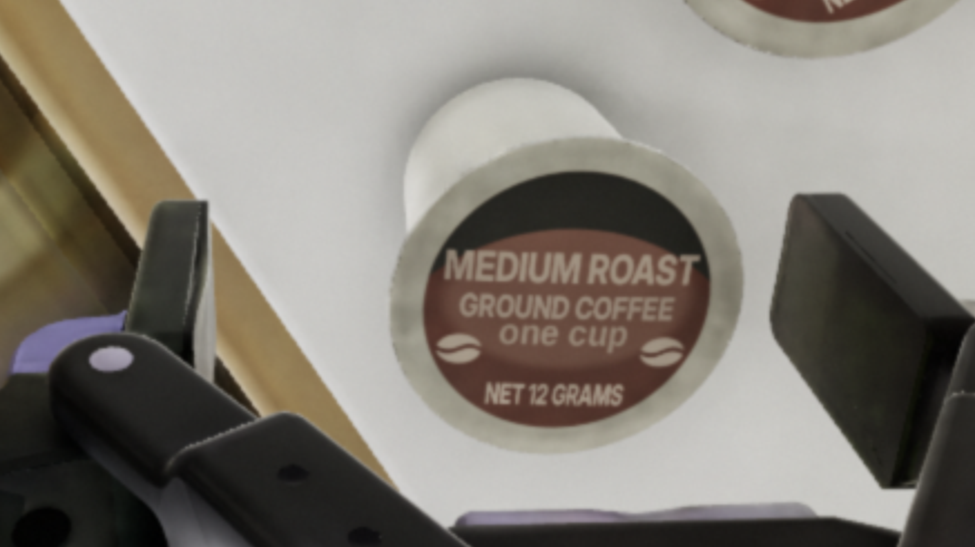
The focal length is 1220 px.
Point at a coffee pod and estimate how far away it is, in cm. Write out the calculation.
Position in the image: (603, 248)
Edges: (404, 188), (702, 383)
Apparent size = sqrt((702 - 404)^2 + (383 - 188)^2) = 356 px
True size: about 5.3 cm
Distance from the camera = focal length * true size / apparent size = 1220 * 5.3 / 356 = 18.2 cm
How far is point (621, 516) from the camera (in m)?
0.10
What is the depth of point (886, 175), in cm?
21.5
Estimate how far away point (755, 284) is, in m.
0.22
